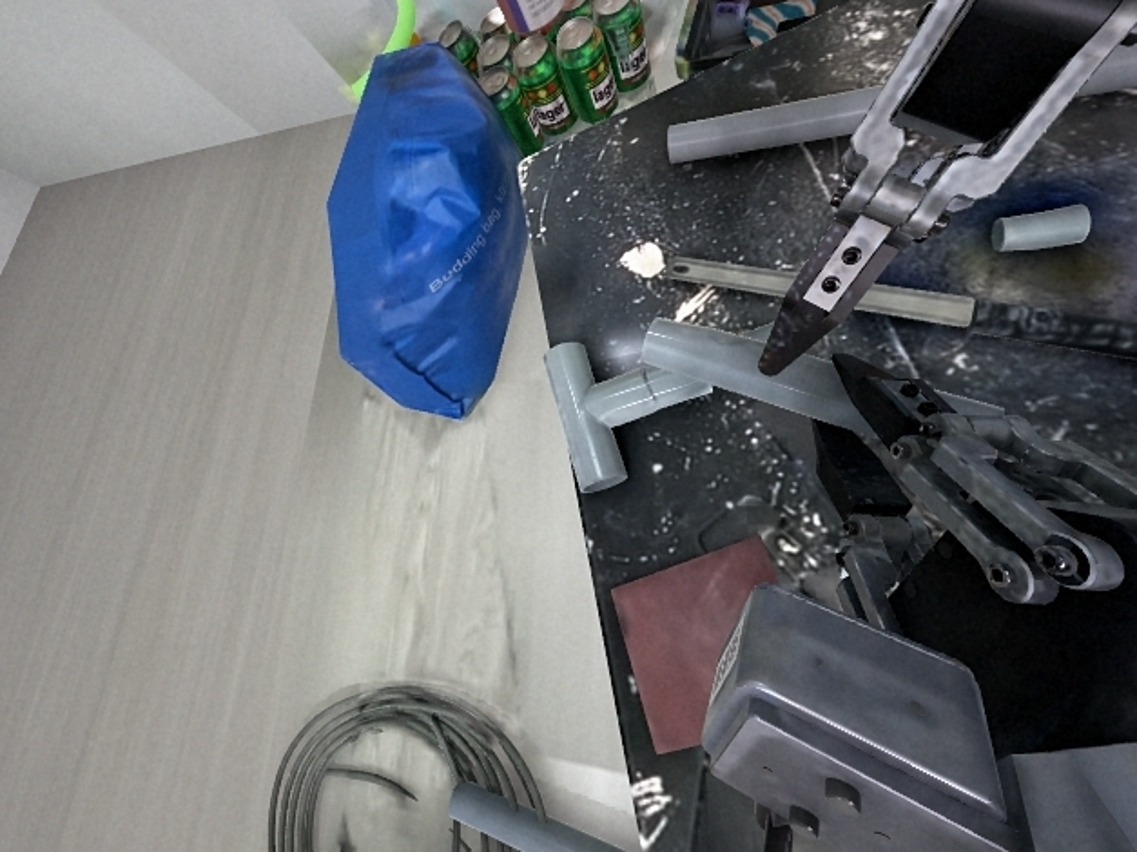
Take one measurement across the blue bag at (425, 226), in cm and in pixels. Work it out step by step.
True size ≈ 42.4 cm
Edges: (388, 396), (462, 65)
Size in pixels = √((462 − 388)² + (396 − 65)²) = 339 px
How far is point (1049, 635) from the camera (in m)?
0.091
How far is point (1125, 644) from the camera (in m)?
0.079
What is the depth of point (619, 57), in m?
0.610
